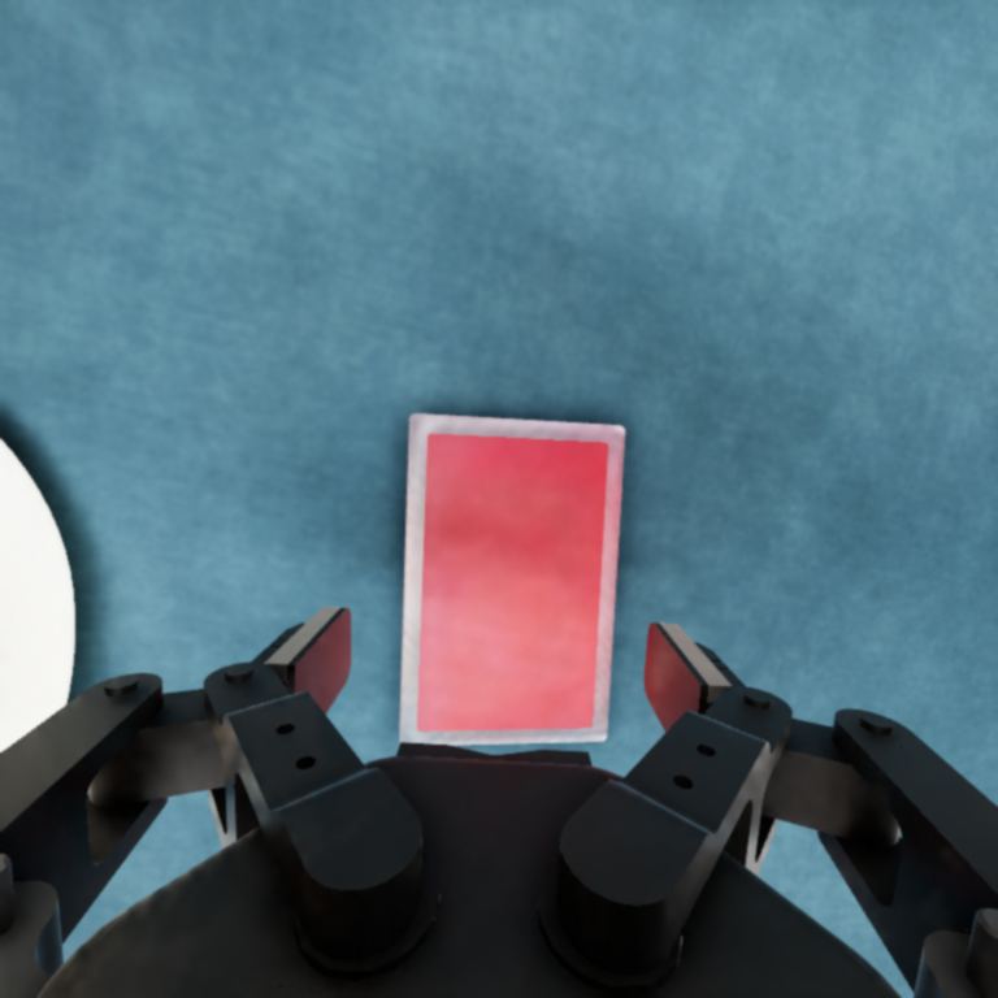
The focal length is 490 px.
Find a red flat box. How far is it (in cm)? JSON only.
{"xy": [519, 547], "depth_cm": 18.3}
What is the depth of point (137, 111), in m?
0.156
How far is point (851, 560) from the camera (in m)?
0.213
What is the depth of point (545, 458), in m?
0.179
